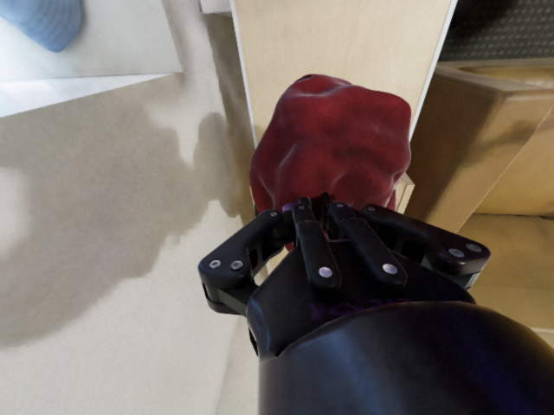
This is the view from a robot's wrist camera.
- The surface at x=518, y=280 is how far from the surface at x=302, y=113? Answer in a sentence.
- The 3D distance between the surface at x=302, y=113 and the surface at x=518, y=280 comes to 38.8 inches.
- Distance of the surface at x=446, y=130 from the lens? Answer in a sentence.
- The z-distance from the camera to the surface at x=446, y=130 is 19.7 inches.
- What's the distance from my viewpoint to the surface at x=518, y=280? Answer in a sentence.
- The picture puts the surface at x=518, y=280 at a depth of 26.1 inches.
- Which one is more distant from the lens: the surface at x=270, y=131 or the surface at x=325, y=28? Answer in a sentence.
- Of the surface at x=270, y=131 and the surface at x=325, y=28, the more remote from the camera is the surface at x=325, y=28.
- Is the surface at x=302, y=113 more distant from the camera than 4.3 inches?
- yes
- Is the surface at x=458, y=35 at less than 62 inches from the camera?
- yes
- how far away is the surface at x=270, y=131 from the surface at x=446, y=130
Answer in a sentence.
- In the real scene, the surface at x=446, y=130 and the surface at x=270, y=131 are separated by 21.5 inches, point to point.
